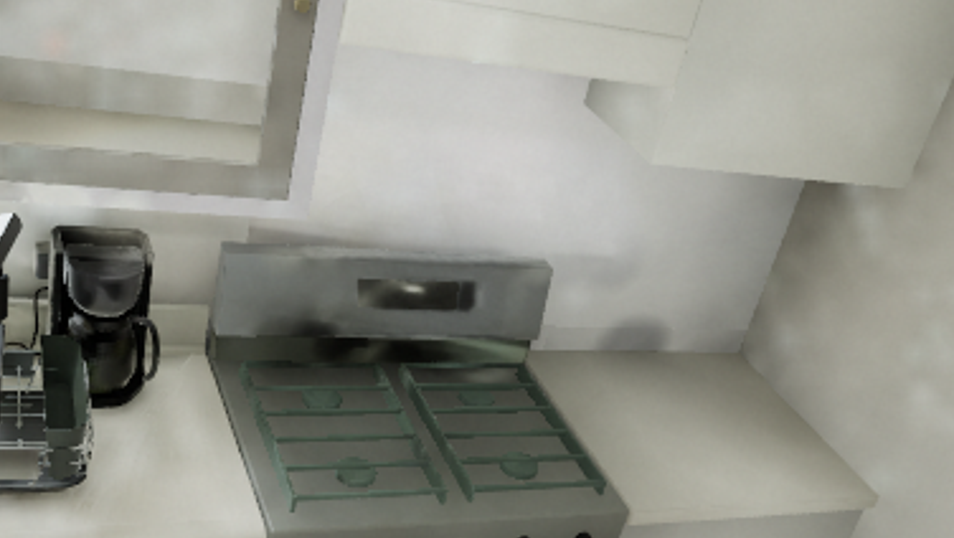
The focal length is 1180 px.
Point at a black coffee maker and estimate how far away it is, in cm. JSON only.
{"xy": [115, 282], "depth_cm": 215.5}
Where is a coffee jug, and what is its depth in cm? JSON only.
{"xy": [112, 338], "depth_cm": 224.4}
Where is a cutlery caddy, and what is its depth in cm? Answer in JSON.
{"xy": [69, 361], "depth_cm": 222.4}
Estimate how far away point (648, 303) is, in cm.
304.2
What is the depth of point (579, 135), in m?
2.68
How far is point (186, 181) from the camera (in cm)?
203.0
